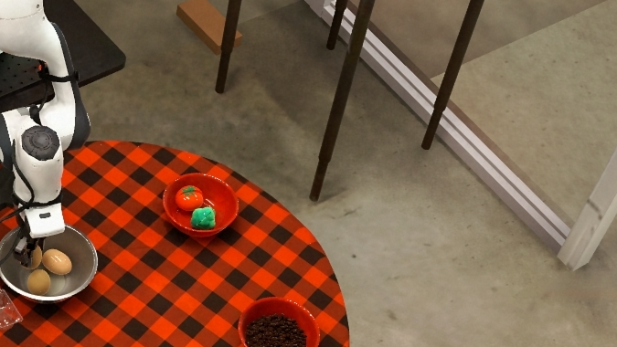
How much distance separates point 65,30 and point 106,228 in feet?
1.657

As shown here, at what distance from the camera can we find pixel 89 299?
8.655ft

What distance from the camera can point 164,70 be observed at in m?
4.166

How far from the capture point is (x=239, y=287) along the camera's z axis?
2.732 metres

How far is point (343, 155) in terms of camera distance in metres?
4.071

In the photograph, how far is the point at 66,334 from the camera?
2574 mm

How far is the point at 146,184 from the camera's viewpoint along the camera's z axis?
2.864 m

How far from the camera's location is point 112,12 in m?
4.299

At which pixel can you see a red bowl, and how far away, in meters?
(312, 326), 2.646 meters

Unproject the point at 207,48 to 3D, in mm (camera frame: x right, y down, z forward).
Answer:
(-326, -400, 4268)

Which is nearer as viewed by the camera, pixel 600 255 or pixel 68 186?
pixel 68 186

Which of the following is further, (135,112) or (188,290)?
(135,112)

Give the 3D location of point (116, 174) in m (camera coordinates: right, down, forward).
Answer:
(-0.415, 0.003, 2.867)

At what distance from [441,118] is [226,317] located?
169.4 cm

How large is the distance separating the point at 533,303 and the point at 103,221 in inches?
60.19

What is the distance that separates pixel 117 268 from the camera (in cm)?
270.3

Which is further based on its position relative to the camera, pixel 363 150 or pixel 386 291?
pixel 363 150

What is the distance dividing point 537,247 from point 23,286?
1836 millimetres
